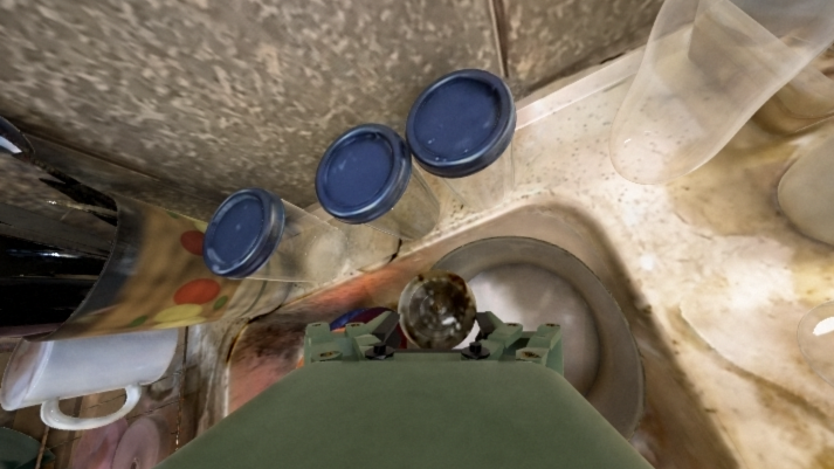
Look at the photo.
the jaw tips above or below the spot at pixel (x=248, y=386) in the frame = above
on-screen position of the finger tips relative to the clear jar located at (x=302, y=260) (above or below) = below
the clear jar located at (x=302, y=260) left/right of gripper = left
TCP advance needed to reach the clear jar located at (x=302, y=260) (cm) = 5.7
